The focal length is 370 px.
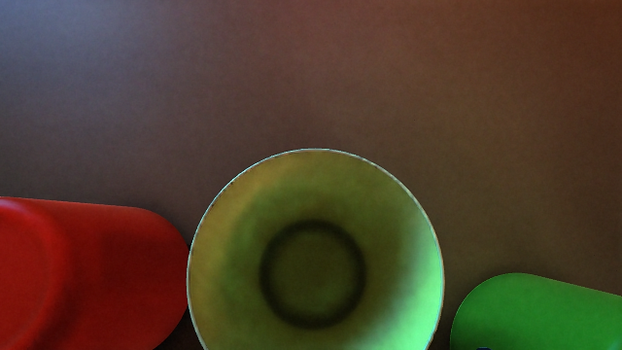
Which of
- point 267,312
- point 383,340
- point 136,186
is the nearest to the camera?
point 383,340

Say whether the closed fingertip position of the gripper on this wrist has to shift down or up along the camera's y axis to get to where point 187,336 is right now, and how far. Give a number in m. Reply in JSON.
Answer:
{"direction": "down", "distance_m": 0.026}

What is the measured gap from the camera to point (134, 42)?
23.0 centimetres

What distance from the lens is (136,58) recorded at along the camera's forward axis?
0.23m

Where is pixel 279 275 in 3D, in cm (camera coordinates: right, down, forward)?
(-1.6, 5.2, 19.3)

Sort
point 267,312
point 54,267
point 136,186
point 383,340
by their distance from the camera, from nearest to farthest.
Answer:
1. point 54,267
2. point 383,340
3. point 267,312
4. point 136,186

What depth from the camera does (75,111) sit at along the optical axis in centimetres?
21.8

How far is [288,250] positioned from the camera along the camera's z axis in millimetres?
197

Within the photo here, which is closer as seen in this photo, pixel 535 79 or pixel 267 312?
pixel 267 312

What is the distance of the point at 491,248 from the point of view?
19.9 centimetres

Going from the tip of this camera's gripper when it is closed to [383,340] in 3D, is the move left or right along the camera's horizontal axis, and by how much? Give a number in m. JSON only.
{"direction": "right", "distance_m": 0.026}

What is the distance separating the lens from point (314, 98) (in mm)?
221

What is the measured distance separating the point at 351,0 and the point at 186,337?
219mm

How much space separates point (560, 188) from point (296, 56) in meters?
0.17

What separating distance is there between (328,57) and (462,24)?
8.8 cm

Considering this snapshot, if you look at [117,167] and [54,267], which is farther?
[117,167]

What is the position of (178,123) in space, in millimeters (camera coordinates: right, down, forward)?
(-77, -30, 216)

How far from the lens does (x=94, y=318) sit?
4.86 inches

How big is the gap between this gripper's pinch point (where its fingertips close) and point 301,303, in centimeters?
8.9

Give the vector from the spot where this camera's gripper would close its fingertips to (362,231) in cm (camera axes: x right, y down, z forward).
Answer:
(2.5, -2.8, 7.6)

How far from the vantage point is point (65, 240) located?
115 mm

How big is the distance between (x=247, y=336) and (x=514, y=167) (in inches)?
6.68

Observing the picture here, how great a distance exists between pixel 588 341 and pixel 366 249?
92mm

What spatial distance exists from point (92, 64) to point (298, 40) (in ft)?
0.41

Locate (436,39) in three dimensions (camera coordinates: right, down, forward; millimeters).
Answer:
(79, -85, 233)

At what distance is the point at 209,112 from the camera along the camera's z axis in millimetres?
218
